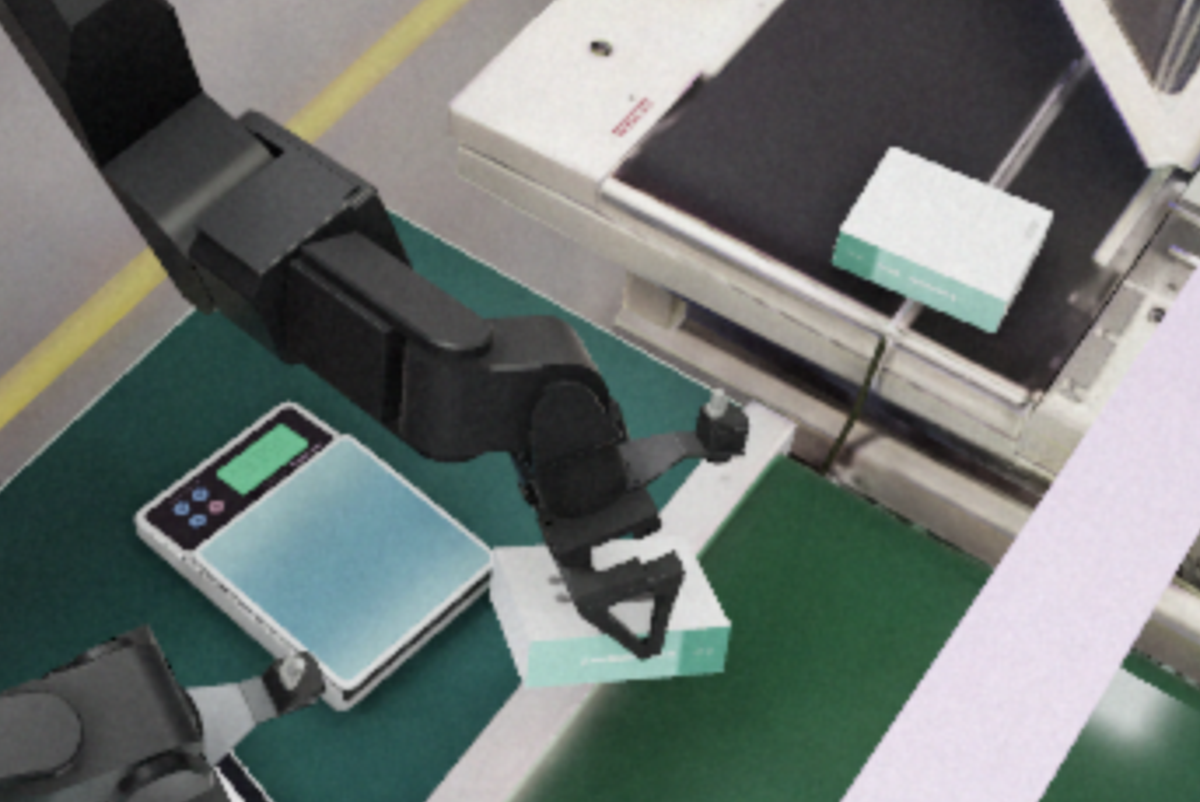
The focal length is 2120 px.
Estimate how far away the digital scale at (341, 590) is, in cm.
147.9
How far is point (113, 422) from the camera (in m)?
1.508
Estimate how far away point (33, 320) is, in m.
2.533
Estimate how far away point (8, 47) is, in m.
2.810
